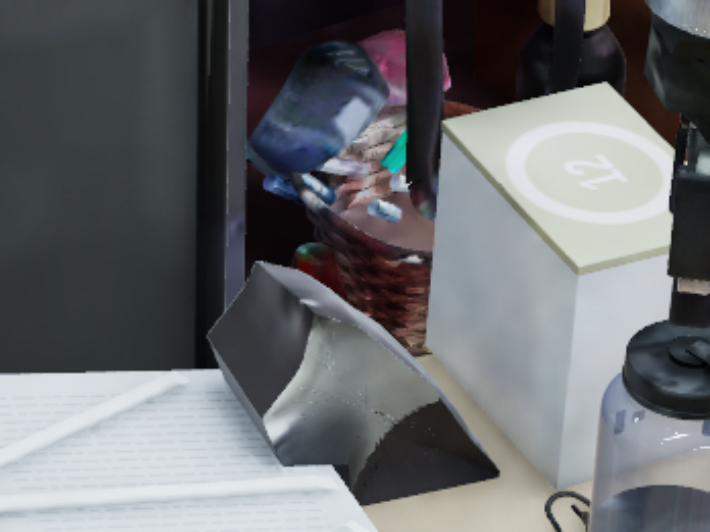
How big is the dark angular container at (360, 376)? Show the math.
True span ≈ 15.6 cm
Edge pixels: (234, 298), (429, 493)
Span in pixels = √((429 - 234)² + (493 - 298)²) = 276 px
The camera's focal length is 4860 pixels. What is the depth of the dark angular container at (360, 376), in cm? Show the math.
Depth = focal length · true span / span in pixels = 4860 · 15.6 / 276 = 274.7 cm
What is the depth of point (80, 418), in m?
2.660
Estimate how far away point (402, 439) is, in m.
2.724
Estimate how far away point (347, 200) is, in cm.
333.3
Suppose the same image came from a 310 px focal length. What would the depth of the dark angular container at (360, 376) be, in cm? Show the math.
Depth = focal length · true span / span in pixels = 310 · 15.6 / 276 = 17.5 cm
